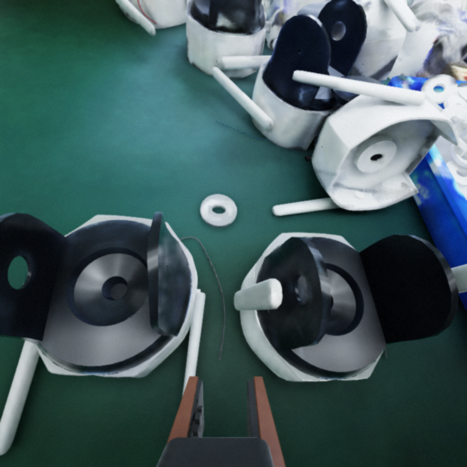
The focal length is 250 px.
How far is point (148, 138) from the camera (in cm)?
32.9
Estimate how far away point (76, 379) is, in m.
0.210
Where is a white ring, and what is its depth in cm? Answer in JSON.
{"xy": [216, 219], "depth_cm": 28.7}
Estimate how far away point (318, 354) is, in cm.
17.6
